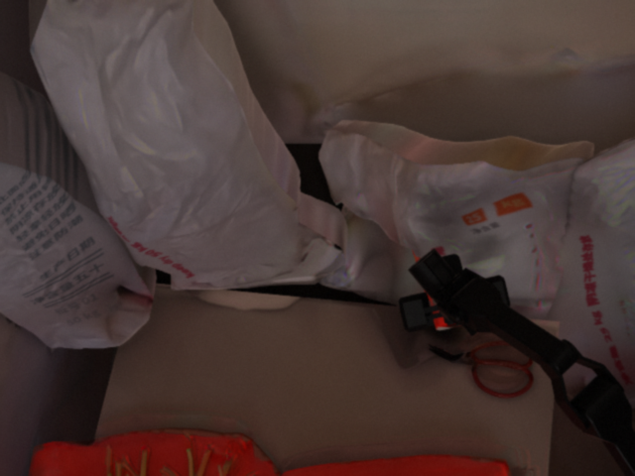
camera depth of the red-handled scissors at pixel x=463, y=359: 205 centimetres
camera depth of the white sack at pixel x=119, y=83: 169 centimetres
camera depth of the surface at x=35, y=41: 167 centimetres
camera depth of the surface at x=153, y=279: 207 centimetres
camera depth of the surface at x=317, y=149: 236 centimetres
